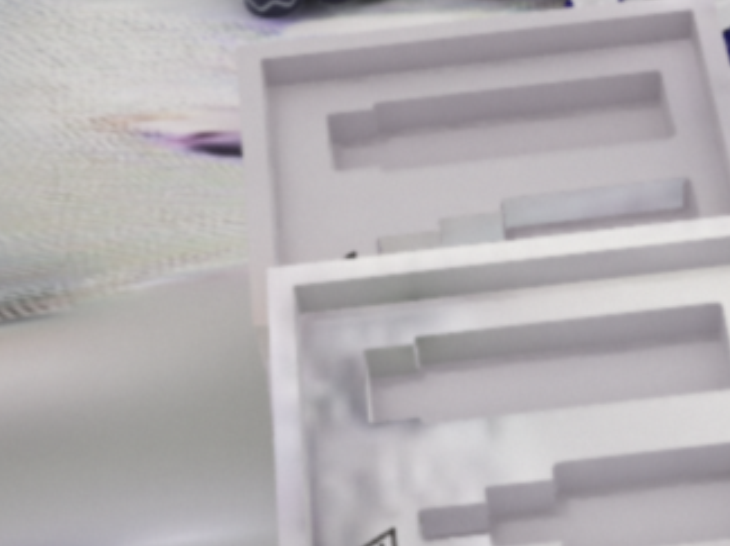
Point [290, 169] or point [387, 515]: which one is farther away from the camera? Point [290, 169]
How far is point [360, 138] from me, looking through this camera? 80.4 cm
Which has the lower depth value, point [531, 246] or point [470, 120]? Point [531, 246]
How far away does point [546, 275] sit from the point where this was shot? 68.1 cm
